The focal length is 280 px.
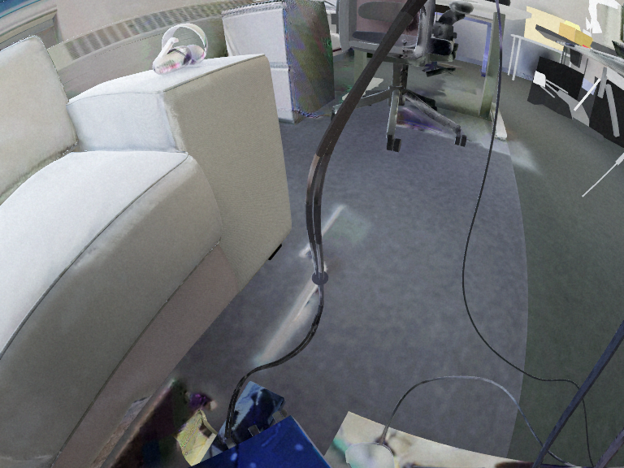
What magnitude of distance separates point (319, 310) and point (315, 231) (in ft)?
0.446

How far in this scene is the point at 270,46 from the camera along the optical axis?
110.1 centimetres

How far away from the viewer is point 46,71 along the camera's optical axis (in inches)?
17.47

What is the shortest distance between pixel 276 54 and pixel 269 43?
0.070 meters

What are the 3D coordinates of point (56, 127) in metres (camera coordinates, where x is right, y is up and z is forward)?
(-0.716, 0.297, 0.501)

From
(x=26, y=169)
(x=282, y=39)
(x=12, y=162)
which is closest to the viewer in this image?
(x=12, y=162)

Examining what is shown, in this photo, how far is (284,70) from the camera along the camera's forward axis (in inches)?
46.19

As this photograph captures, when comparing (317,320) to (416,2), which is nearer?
(416,2)

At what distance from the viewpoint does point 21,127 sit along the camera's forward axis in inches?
15.92

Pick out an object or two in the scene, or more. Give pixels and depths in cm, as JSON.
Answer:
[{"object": "filing cabinet drawer", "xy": [248, 36], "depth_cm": 110.1}, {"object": "thin cable", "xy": [567, 411], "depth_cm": 8.9}, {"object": "white ring", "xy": [171, 57], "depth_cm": 34.4}]

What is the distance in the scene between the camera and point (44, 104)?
1.486 ft

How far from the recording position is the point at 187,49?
0.376 metres

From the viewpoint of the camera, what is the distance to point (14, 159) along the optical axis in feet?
1.321

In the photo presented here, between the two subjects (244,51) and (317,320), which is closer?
(317,320)

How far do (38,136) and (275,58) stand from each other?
1056 mm

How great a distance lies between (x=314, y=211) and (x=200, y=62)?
45.2 cm

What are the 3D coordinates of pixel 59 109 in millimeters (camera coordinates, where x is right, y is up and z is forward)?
(-722, 357, 501)

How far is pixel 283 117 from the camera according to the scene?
136.6 centimetres
